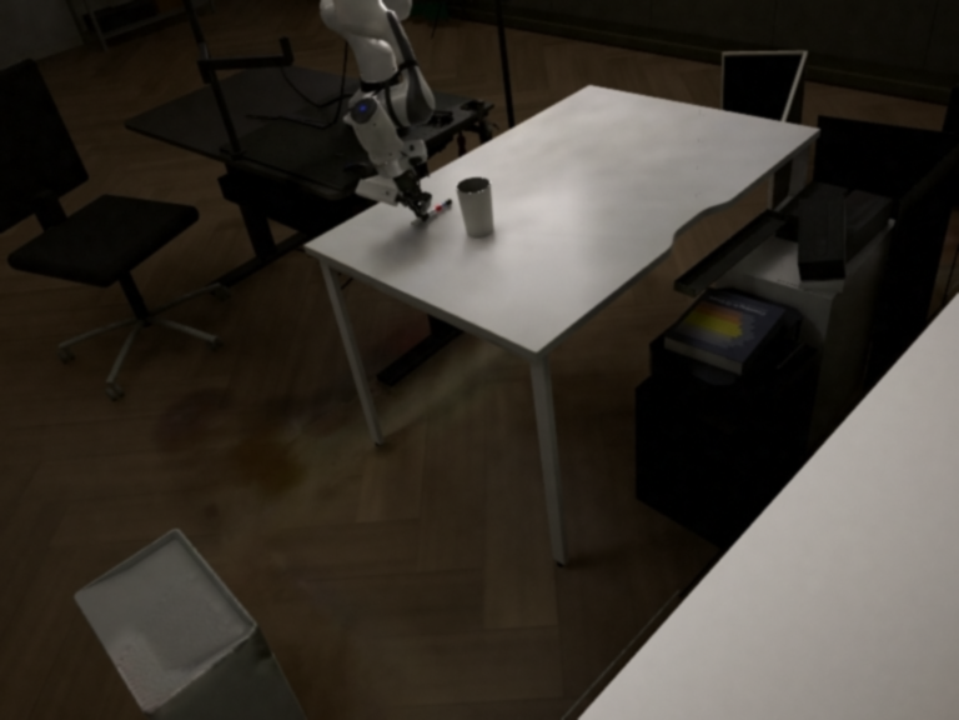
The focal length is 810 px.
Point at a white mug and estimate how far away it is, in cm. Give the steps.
Pixel: (475, 204)
Endpoints: (472, 177), (479, 238)
Size in pixels = sqrt((479 - 472)^2 + (238 - 177)^2) = 61 px
Real size ≈ 15.0 cm
Depth = focal length * real size / size in pixels = 810 * 15.0 / 61 = 199.2 cm
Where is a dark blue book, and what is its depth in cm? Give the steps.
Pixel: (727, 336)
Endpoints: (683, 314), (767, 344)
Size in pixels = sqrt((767 - 683)^2 + (344 - 314)^2) = 89 px
Real size ≈ 20.9 cm
Depth = focal length * real size / size in pixels = 810 * 20.9 / 89 = 190.2 cm
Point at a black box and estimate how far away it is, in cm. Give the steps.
Pixel: (827, 241)
Endpoints: (821, 196), (821, 278)
Size in pixels = 278 - 196 = 82 px
Real size ≈ 21.1 cm
Depth = focal length * real size / size in pixels = 810 * 21.1 / 82 = 208.4 cm
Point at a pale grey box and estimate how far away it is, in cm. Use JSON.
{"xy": [169, 648], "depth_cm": 147.2}
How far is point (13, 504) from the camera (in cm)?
254.0
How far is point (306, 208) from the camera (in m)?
2.817
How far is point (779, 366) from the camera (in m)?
1.852
